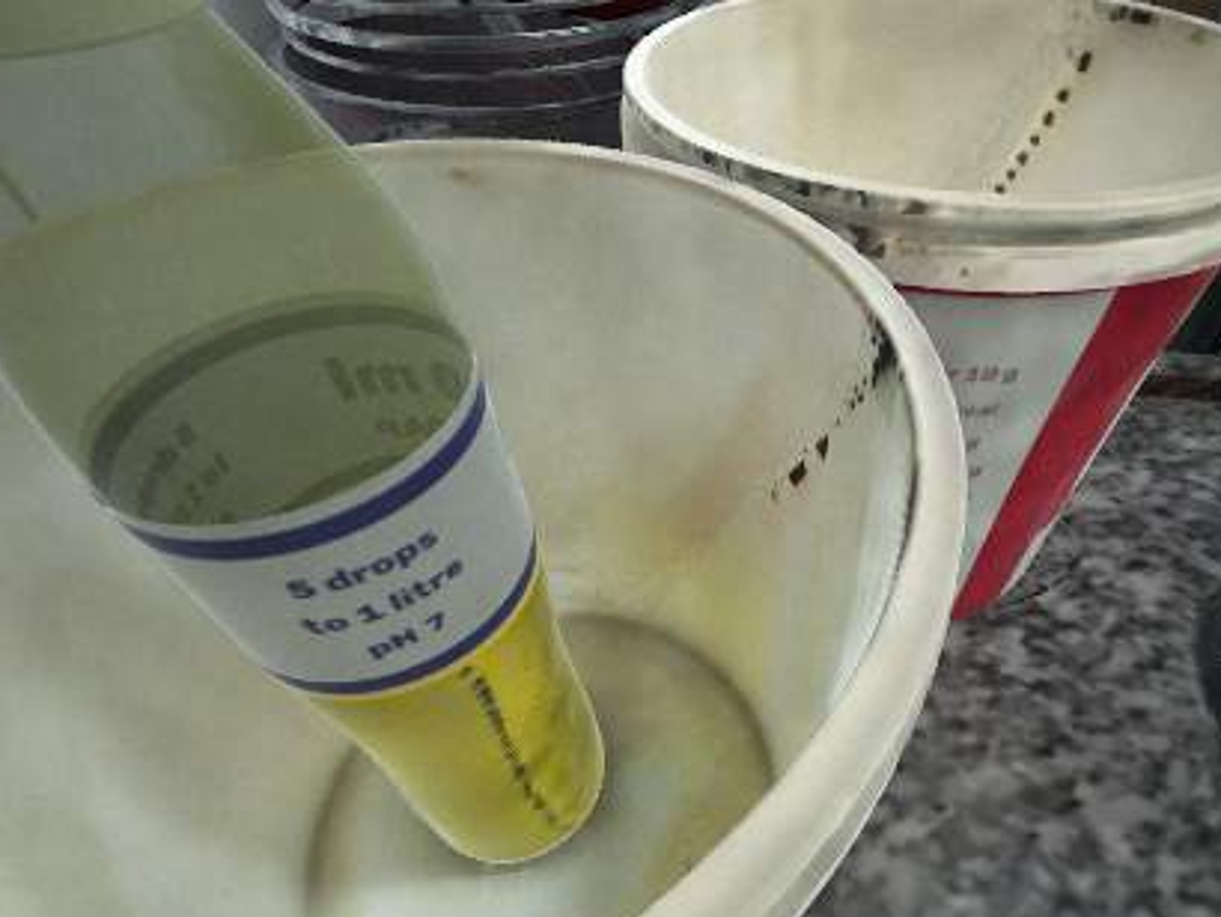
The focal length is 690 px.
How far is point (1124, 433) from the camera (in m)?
0.346
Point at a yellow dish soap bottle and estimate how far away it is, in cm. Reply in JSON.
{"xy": [123, 299], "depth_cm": 7.2}
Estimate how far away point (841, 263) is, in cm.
11.9
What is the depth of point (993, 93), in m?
0.262
